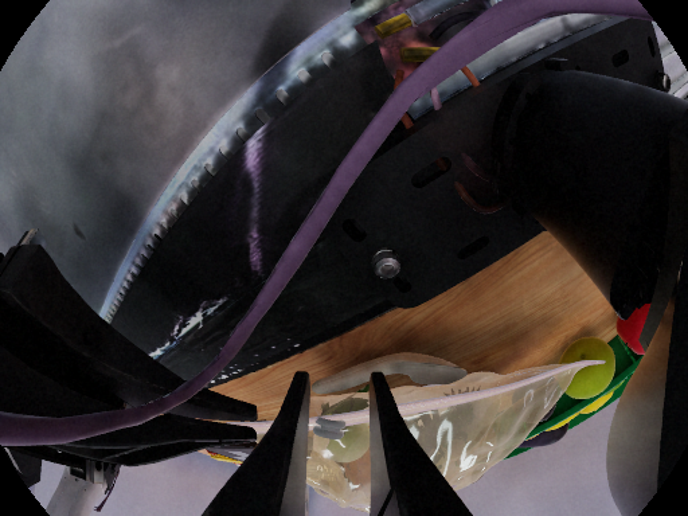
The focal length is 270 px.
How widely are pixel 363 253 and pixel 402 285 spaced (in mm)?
30

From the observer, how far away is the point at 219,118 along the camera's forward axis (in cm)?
9.0

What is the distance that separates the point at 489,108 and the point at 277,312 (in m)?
0.147

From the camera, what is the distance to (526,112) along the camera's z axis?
2.38 inches

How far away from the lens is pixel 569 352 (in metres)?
0.193

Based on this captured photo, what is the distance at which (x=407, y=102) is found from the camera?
4.8cm

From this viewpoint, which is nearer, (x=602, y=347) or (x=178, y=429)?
(x=178, y=429)

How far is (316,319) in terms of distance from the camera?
0.159m

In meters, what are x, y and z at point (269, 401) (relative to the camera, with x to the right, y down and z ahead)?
(-0.078, 0.149, 0.247)

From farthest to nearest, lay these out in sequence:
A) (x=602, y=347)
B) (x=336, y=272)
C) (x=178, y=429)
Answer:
(x=602, y=347) → (x=336, y=272) → (x=178, y=429)

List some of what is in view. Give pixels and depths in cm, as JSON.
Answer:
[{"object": "white elongated vegetable", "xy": [417, 366], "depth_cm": 15.6}]

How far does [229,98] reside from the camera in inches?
3.35

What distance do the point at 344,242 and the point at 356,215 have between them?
1.2 cm

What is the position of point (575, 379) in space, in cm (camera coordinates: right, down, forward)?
(22.0, 11.5, 17.0)

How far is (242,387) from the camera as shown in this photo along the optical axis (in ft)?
0.751

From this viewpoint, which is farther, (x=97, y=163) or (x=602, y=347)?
(x=602, y=347)

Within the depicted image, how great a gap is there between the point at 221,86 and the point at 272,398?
26.4cm

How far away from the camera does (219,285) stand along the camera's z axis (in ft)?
0.453
